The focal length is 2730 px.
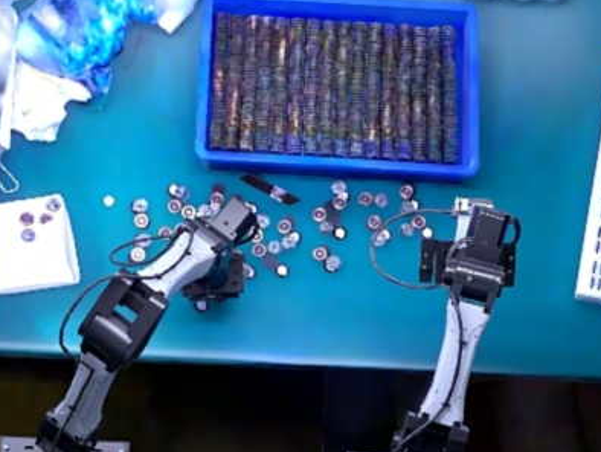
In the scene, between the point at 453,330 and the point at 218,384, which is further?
the point at 218,384

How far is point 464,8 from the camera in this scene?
4622 millimetres

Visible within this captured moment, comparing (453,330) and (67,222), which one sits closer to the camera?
(453,330)

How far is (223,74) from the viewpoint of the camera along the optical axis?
457.6cm

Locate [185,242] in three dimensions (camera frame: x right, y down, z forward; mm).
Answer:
(-177, 25, 4183)

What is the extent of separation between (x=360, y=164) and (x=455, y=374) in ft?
2.135

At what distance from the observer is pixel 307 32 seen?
4625mm

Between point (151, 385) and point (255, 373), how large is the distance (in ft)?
0.619

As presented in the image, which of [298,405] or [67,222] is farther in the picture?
[298,405]

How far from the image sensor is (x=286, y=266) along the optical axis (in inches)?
177.98

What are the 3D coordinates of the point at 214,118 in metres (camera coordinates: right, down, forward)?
(-0.144, -0.179, 4.547)

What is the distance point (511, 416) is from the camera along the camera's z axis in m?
5.278

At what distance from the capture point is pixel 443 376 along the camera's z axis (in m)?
3.962

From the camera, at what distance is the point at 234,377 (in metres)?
4.925

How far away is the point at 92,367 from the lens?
4111 millimetres

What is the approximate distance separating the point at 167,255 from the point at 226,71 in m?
0.542

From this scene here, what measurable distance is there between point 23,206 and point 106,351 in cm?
53.1
